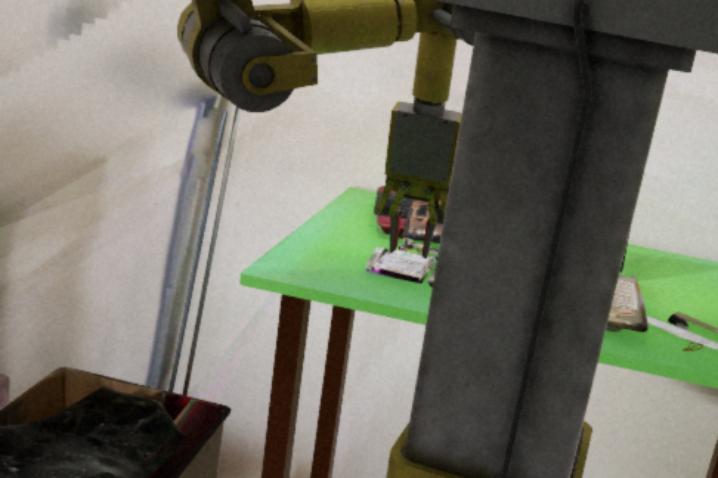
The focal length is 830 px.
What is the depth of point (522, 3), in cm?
49.1
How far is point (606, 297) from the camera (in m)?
0.55
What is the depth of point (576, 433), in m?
0.58
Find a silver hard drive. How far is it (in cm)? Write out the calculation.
Location: (407, 267)
Edge pixels: (369, 259), (429, 270)
Apparent size = √((429 - 369)² + (270 - 259)²) = 61 px
Actual size ≈ 8.7 cm
Distance from the camera = focal length · actual size / apparent size = 830 · 8.7 / 61 = 118.4 cm
